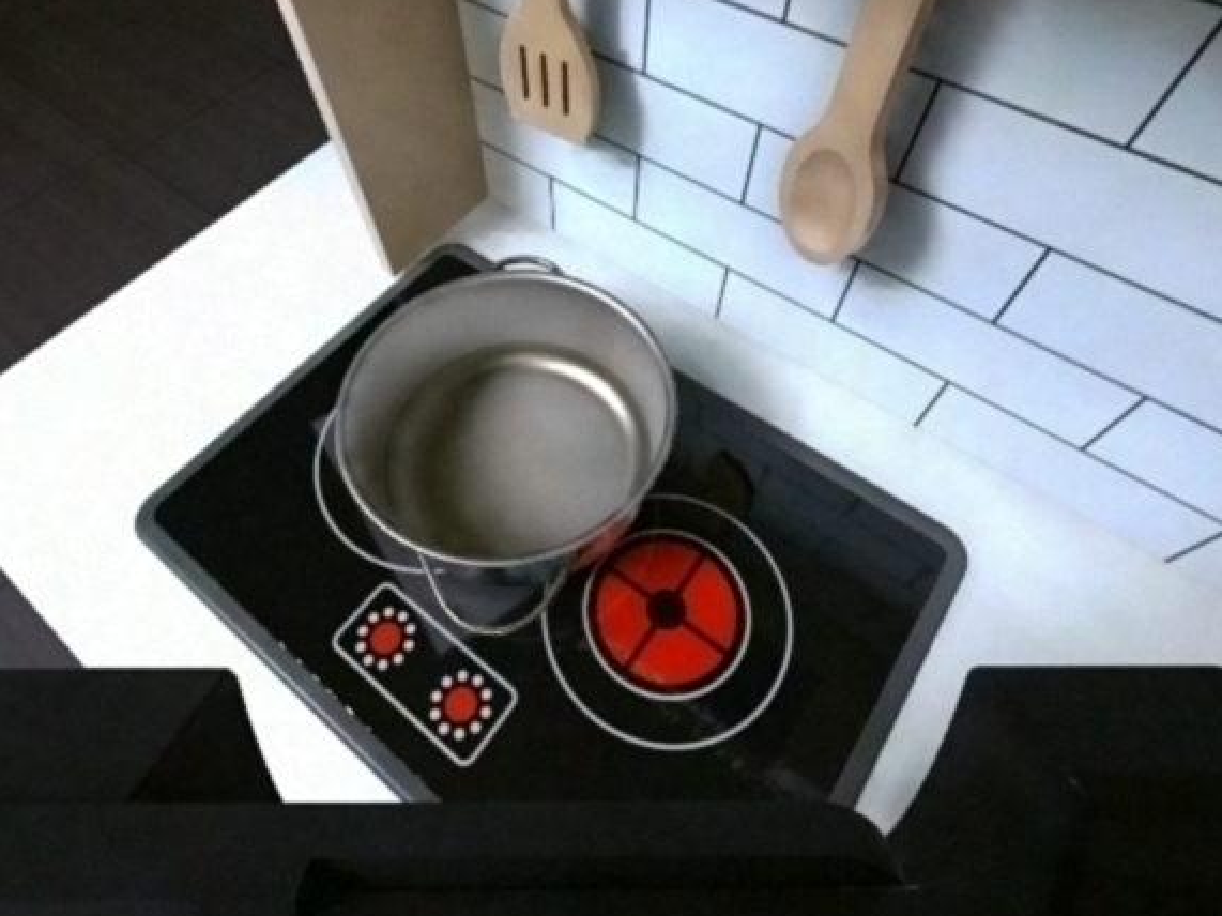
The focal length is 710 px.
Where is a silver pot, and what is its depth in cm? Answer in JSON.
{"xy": [521, 414], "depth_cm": 30.9}
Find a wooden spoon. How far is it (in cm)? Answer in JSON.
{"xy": [831, 165], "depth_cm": 21.6}
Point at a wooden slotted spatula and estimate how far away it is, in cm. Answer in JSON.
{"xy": [559, 58], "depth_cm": 25.5}
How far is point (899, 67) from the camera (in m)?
0.18
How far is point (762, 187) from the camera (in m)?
0.27
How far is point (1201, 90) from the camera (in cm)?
16.5
